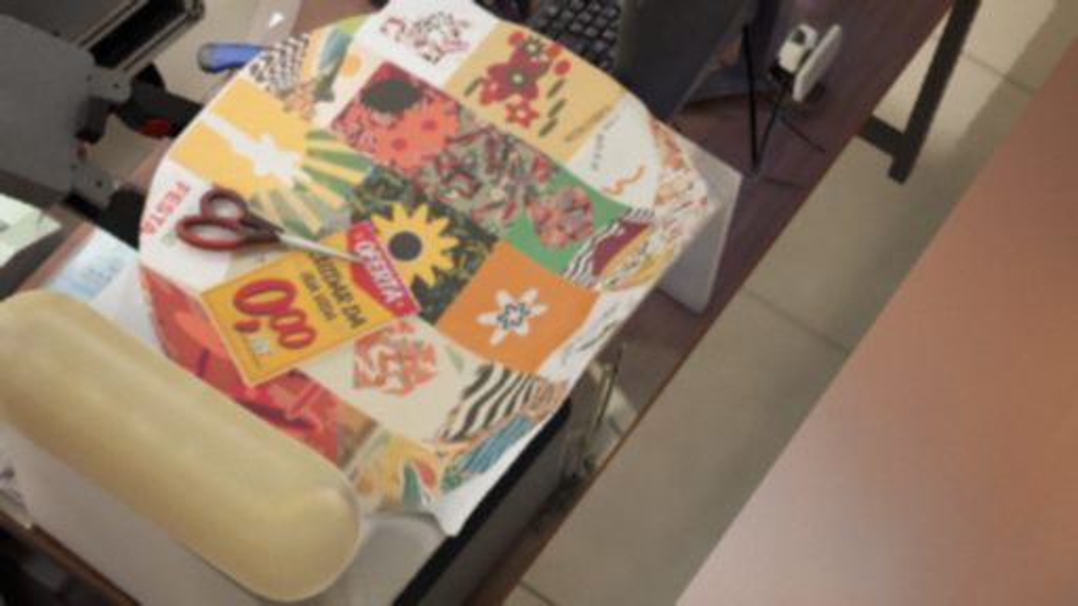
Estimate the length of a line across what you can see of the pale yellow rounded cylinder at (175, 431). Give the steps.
Physical size ≈ 13.0 cm
Edges: (126, 506), (208, 383)
Size in the image = sqrt((208 - 126)^2 + (506 - 383)^2) = 148 px
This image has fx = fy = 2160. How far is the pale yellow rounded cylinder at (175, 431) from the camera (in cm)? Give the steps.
Distance from the camera = focal length * physical size / size in the image = 2160 * 13.0 / 148 = 189.7 cm
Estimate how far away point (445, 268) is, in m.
2.089
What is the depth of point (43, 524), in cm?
219.5
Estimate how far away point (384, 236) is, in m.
2.102
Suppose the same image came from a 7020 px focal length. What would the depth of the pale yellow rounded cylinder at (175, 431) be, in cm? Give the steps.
Distance from the camera = focal length * physical size / size in the image = 7020 * 13.0 / 148 = 616.6 cm
